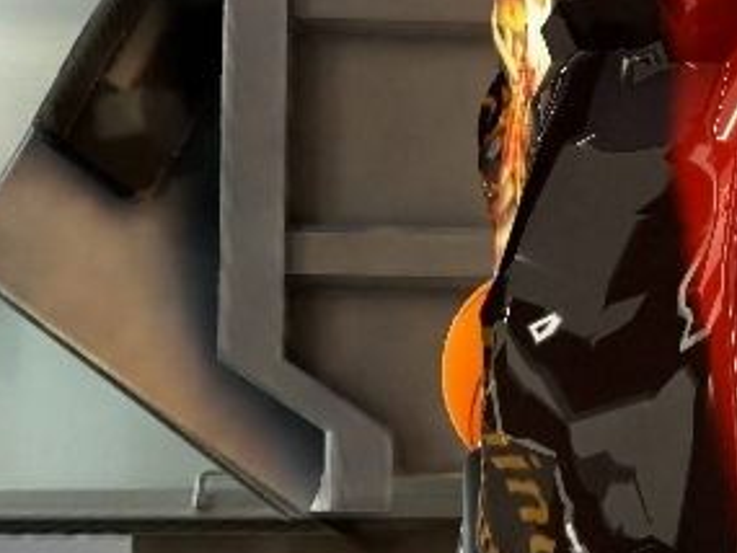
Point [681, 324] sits thirteen centimetres from the camera.
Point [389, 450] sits eighty-nine centimetres from the camera.
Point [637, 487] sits thirteen centimetres from the camera.
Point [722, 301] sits thirteen centimetres from the camera.
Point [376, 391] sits ninety centimetres from the camera.
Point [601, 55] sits fourteen centimetres from the camera.
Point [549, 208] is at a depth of fourteen centimetres.
